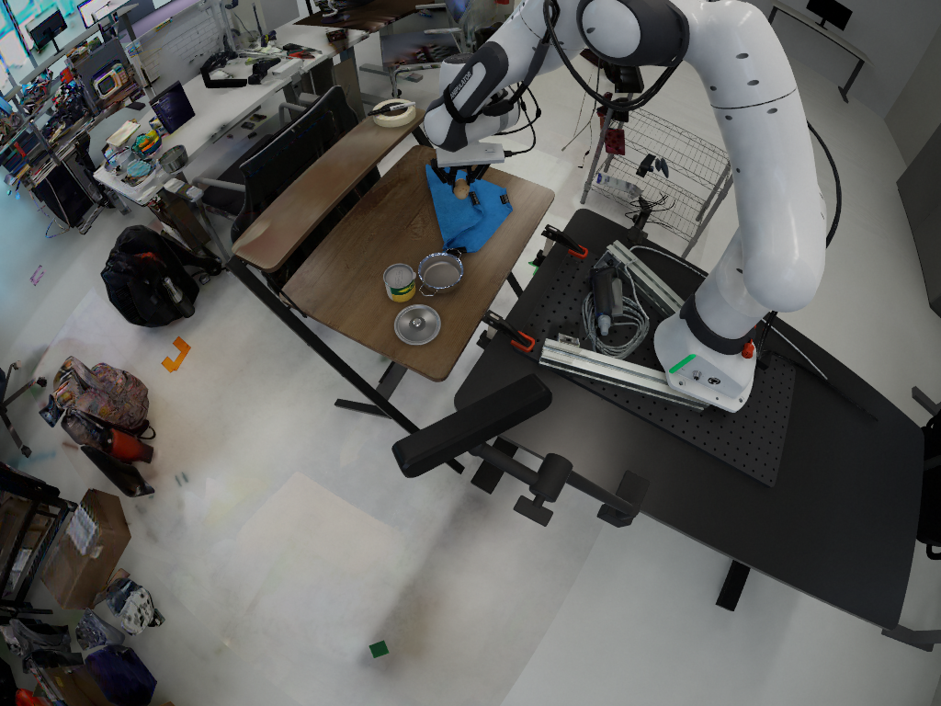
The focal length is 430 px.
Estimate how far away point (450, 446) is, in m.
0.415
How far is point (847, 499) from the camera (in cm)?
65.7
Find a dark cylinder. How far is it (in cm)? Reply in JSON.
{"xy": [606, 305], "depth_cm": 77.1}
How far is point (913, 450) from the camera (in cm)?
70.0
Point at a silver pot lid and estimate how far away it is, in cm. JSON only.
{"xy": [425, 322], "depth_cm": 89.4}
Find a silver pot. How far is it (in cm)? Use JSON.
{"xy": [436, 273], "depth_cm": 95.3}
